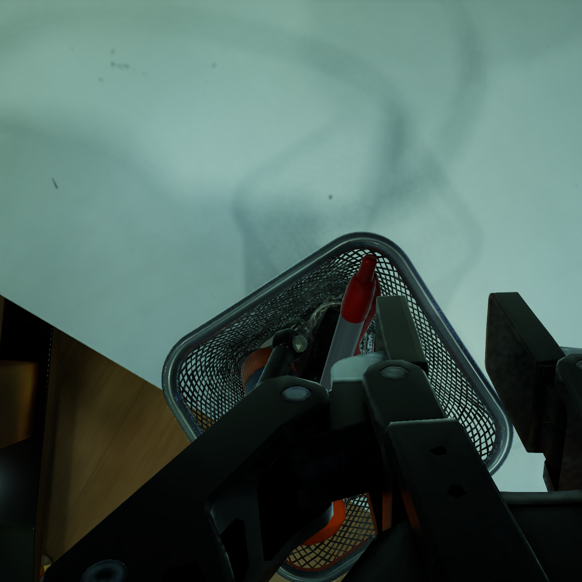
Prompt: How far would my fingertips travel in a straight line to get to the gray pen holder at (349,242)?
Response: About 7.4 cm

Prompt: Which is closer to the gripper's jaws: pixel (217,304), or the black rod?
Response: The black rod

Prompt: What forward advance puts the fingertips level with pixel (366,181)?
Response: About 19.2 cm

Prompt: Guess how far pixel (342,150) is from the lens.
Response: About 35.1 cm

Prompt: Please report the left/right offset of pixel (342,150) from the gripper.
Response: Left by 1.7 cm

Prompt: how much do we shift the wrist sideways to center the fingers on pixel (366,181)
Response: Left by 0.5 cm

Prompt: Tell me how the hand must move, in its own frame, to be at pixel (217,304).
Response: Left by 8.1 cm, down by 6.3 cm, forward by 16.3 cm

